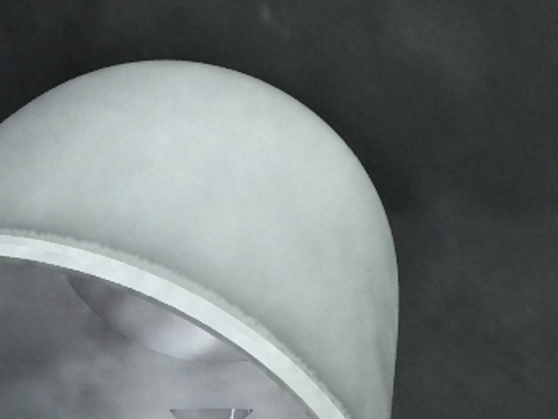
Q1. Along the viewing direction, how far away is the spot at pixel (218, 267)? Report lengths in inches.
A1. 5.4 in

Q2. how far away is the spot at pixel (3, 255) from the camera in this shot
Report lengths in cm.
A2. 12.4 cm

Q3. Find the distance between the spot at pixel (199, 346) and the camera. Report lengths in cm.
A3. 23.3 cm

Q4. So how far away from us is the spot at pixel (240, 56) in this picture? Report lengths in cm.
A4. 21.4 cm

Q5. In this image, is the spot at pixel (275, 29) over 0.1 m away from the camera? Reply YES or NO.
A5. YES

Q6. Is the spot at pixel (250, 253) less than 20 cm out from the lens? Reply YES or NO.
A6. YES

